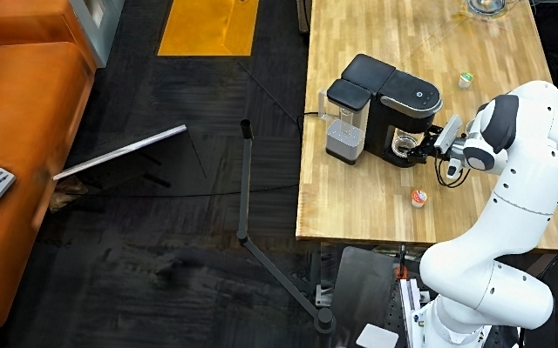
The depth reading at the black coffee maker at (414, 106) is 4.4 feet.
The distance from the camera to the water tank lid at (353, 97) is 4.5 feet.
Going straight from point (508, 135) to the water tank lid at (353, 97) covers 1.8 feet.
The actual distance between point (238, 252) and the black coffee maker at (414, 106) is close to 4.1 feet.
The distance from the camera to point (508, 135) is 2.9 feet.
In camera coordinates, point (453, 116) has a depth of 4.6 feet.
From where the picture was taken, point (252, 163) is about 8.3 feet away.
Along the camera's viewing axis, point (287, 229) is 7.6 feet out.
